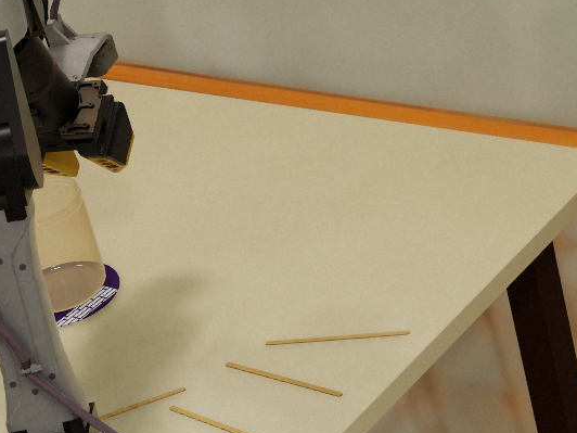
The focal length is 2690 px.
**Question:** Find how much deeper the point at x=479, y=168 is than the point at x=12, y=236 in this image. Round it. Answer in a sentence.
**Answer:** Subtracting the depth of the point at x=12, y=236 from that of the point at x=479, y=168 gives 2 ft.

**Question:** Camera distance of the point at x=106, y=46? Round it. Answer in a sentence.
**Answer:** The z-distance from the camera to the point at x=106, y=46 is 8 ft.

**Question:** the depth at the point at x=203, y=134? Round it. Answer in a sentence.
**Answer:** Looking through the camera, the point at x=203, y=134 is about 10 ft away.

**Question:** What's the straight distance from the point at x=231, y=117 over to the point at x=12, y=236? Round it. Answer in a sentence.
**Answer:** Measured point to point, the point at x=231, y=117 and the point at x=12, y=236 are 3 ft apart.

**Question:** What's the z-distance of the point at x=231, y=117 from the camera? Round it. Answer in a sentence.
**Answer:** Looking through the camera, the point at x=231, y=117 is about 10 ft away.

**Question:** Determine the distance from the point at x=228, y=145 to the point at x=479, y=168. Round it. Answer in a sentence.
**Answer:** As the crow flies, the point at x=228, y=145 to the point at x=479, y=168 is 1 ft.

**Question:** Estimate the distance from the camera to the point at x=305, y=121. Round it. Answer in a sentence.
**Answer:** The estimated depth of the point at x=305, y=121 from the camera is 9 ft.

